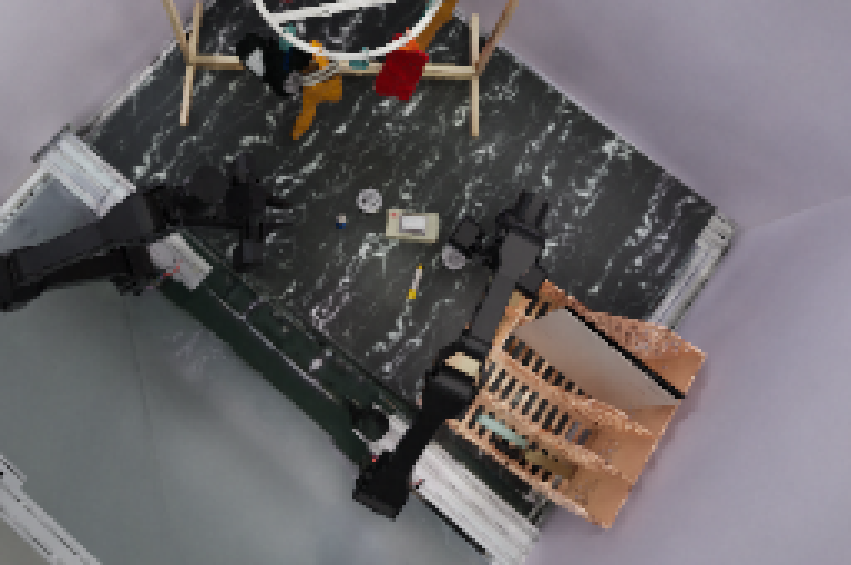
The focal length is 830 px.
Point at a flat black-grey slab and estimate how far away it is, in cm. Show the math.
Pixel: (616, 370)
Edges: (537, 319), (650, 405)
Size in pixels = sqrt((650 - 537)^2 + (405 - 319)^2) = 142 px
Physical size: about 23.3 cm
Depth = focal length * physical size / size in pixels = 830 * 23.3 / 142 = 136.2 cm
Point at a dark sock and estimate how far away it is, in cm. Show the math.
Pixel: (277, 78)
Edges: (236, 52), (302, 77)
Size in pixels = sqrt((302 - 236)^2 + (77 - 52)^2) = 71 px
Physical size: about 12.0 cm
Depth = focal length * physical size / size in pixels = 830 * 12.0 / 71 = 140.3 cm
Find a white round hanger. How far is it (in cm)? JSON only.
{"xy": [287, 34], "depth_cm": 131.3}
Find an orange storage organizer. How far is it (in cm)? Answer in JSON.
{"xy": [633, 456], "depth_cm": 138.3}
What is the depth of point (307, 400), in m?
1.584
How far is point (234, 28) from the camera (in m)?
1.755
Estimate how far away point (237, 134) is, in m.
1.700
